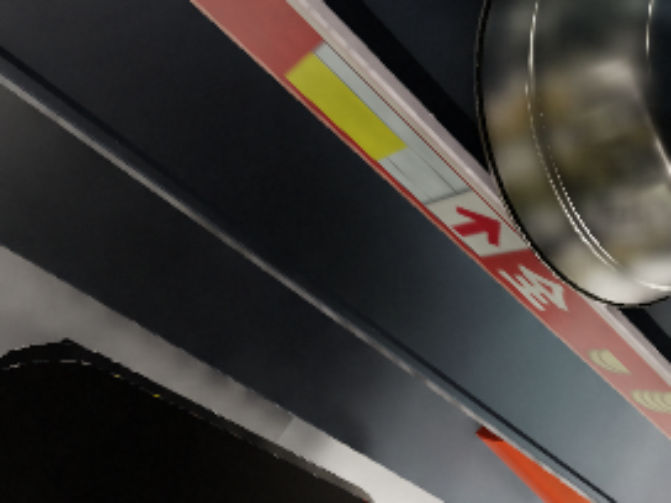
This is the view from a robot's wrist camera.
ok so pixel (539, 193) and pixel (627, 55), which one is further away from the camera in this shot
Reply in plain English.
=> That's pixel (539, 193).
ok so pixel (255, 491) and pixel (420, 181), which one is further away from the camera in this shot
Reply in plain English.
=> That's pixel (255, 491).
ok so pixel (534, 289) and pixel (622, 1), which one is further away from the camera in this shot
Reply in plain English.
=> That's pixel (534, 289).
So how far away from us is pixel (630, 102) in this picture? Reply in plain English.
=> Pixel (630, 102) sits about 14.3 cm away.
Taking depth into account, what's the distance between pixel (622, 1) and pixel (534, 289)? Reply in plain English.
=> Estimated: 11.4 cm.
